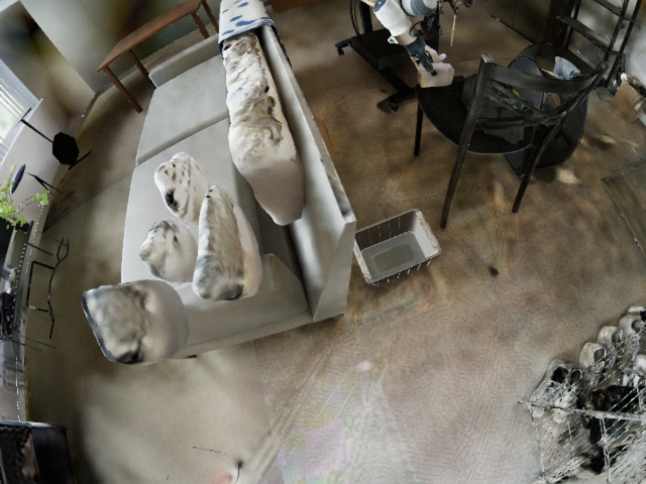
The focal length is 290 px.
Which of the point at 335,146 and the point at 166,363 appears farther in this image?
the point at 335,146

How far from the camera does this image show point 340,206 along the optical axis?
1.759ft

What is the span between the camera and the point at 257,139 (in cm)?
66.8

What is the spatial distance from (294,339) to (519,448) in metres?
1.136

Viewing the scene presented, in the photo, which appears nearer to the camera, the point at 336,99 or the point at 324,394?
the point at 324,394

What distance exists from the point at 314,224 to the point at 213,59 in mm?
1733

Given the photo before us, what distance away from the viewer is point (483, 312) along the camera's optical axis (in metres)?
1.099

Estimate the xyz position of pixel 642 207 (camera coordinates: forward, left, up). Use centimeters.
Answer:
(102.0, -202.2, 22.0)

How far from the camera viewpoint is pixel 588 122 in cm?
134.4

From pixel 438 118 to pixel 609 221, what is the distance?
4.040 feet

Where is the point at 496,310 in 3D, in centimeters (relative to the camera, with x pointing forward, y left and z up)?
(108.8, -75.4, -29.7)

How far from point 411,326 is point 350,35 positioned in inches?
99.94

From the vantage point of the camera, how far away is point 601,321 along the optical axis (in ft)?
2.973

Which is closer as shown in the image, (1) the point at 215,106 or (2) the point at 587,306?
(2) the point at 587,306

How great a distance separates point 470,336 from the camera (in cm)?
107.2

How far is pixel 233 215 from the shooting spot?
652mm

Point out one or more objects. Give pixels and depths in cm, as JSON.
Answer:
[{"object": "open carton", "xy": [620, 100], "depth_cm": 121.5}, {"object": "black chair", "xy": [447, 120], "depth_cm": 97.1}, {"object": "headset", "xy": [443, 73], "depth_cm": 92.1}, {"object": "plastic storage box", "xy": [375, 255], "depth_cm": 131.8}, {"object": "shoe rack", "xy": [586, 412], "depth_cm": 44.6}]

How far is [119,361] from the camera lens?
1.471 feet
